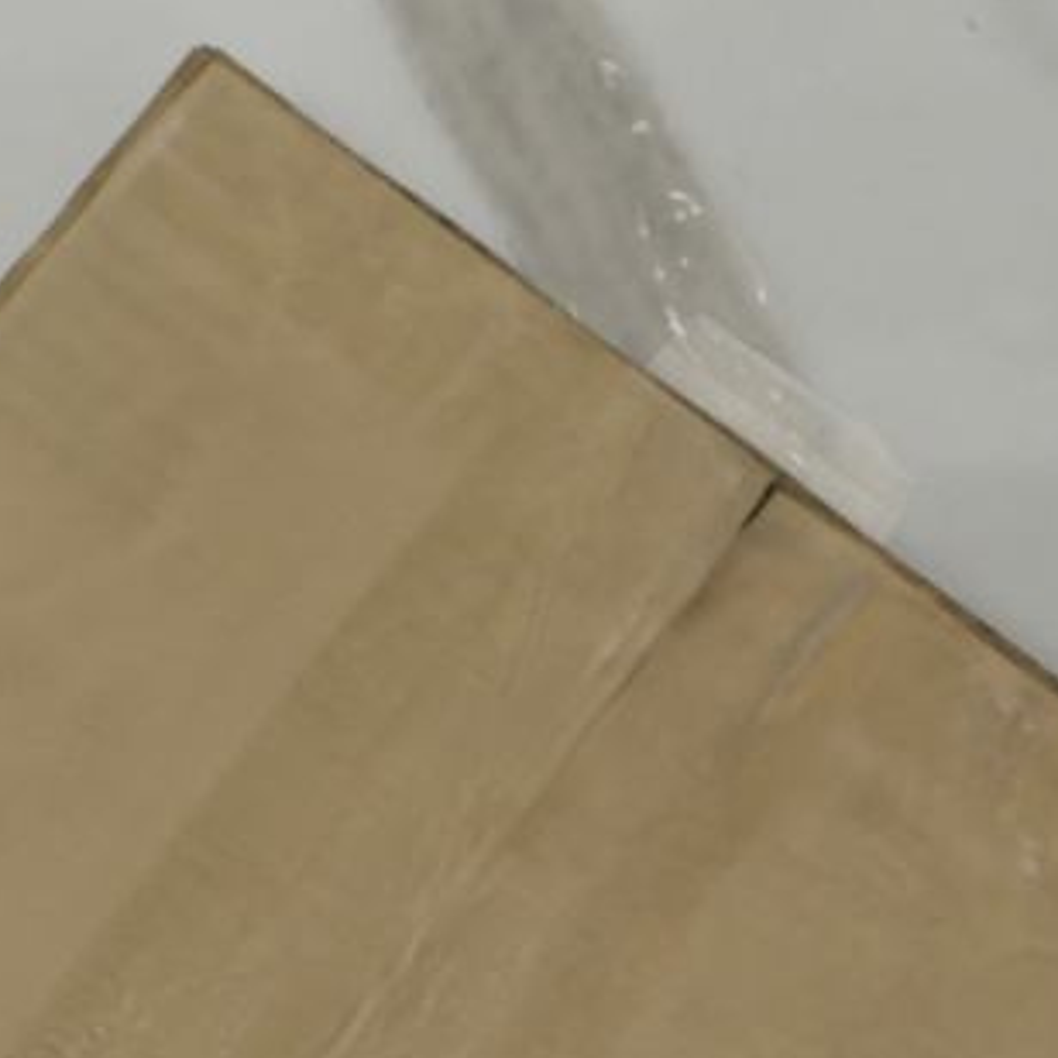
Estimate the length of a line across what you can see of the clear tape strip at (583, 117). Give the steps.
Physical size ~ 4.4 cm
Endpoints: (478, 176), (648, 82)
Size in the image = sqrt((648 - 478)**2 + (176 - 82)**2) = 194 px
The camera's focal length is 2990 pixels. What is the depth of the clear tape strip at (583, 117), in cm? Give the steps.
Depth = focal length * physical size / size in the image = 2990 * 4.4 / 194 = 67.8 cm
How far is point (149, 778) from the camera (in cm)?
46.7
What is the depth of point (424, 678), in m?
0.473
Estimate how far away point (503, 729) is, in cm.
47.2
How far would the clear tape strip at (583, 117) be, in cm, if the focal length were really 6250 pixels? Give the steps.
Depth = focal length * physical size / size in the image = 6250 * 4.4 / 194 = 141.8 cm
